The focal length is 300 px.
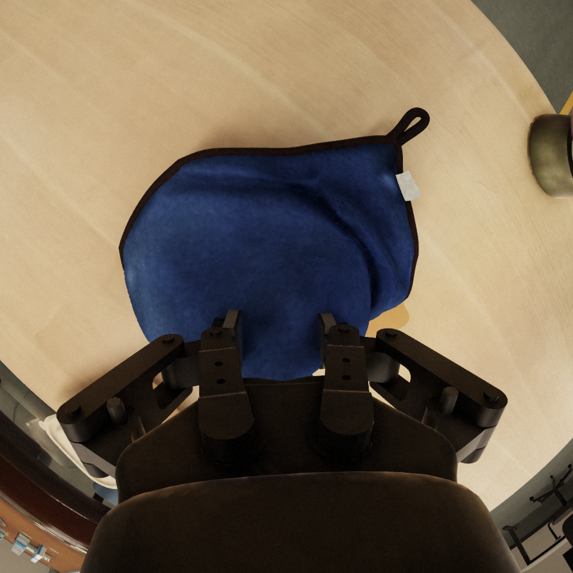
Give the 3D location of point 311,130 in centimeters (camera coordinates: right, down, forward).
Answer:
(1.9, -12.2, 21.1)

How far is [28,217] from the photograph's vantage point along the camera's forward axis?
0.22 metres

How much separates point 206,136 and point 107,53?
13.7cm

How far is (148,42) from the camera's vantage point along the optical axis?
17.6 centimetres

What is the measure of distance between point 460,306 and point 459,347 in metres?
0.05

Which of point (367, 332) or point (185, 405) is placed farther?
point (185, 405)

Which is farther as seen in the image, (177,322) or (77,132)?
(77,132)

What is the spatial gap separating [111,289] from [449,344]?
0.34 m

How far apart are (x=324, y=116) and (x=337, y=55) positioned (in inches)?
2.30

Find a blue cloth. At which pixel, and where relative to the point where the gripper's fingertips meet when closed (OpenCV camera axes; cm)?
[296, 206], offset (1.0, -6.2, 0.9)

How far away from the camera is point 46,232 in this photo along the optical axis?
0.22 m

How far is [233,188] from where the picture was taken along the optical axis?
0.17 m

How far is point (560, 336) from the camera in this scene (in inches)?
11.51

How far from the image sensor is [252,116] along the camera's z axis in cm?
20.5

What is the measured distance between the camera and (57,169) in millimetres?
205

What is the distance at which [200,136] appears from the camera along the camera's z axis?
20.8 cm

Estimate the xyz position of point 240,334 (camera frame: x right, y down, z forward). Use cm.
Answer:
(-2.0, 2.1, 13.0)

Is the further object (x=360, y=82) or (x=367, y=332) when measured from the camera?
(x=367, y=332)
